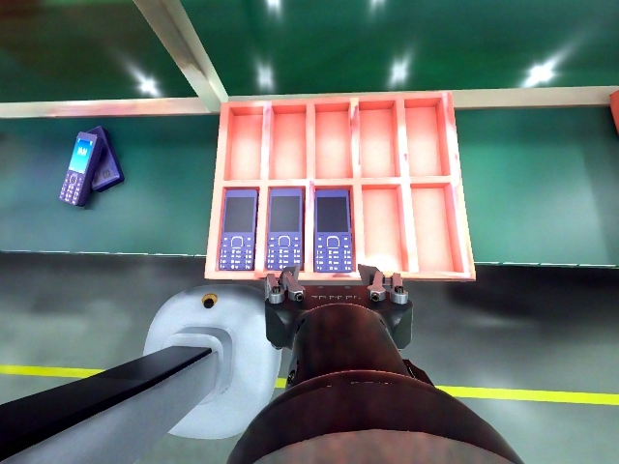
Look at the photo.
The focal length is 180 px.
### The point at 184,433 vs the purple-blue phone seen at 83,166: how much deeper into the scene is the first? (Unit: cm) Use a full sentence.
From the viewpoint, the point at 184,433 is farther than the purple-blue phone seen at 83,166 by approximately 35.6cm.

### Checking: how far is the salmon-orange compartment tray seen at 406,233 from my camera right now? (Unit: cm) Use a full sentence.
As far as I can tell, the salmon-orange compartment tray seen at 406,233 is 27.4cm from the camera.

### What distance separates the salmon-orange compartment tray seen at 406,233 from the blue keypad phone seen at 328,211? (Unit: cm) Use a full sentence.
The salmon-orange compartment tray seen at 406,233 and the blue keypad phone seen at 328,211 sit about 12.1cm from each other.

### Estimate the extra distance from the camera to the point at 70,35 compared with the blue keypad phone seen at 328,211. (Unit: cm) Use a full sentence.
The depth gap between the blue keypad phone seen at 328,211 and the farther point at 70,35 is 15.7cm.

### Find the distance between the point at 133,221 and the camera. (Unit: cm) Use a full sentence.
The range from the camera to the point at 133,221 is 33.7cm.

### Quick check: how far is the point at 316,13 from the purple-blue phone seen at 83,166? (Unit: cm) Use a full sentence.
Going straight from the point at 316,13 to the purple-blue phone seen at 83,166 covers 57.1cm.

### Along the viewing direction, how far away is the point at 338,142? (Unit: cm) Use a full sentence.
The point at 338,142 appears at a camera distance of 32.5cm.

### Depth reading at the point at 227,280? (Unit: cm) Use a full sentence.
The range from the camera to the point at 227,280 is 104.3cm.

